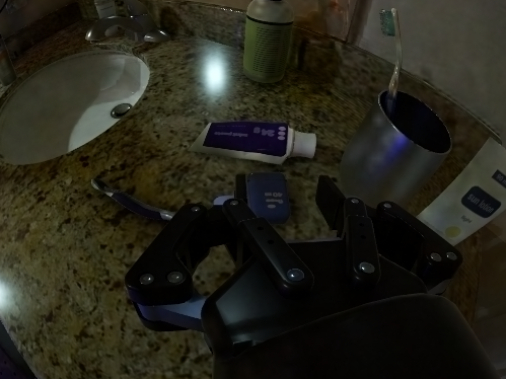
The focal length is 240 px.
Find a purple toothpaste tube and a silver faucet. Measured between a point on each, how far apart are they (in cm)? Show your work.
Purple toothpaste tube: pixel (220, 137), depth ≈ 27.2 cm
Silver faucet: pixel (143, 23), depth ≈ 42.8 cm
Offset across the image ≈ 33.3 cm
Depth offset = 42.8 − 27.2 = 15.6 cm
Distance = √(offset across the image² + depth offset²) = √(33.3² + 15.6²) = 36.8 cm
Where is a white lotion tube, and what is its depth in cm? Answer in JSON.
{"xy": [493, 175], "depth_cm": 8.1}
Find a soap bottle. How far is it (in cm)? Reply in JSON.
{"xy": [271, 28], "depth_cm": 27.7}
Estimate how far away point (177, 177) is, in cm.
25.0
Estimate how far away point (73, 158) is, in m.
0.261
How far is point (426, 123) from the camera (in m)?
0.179
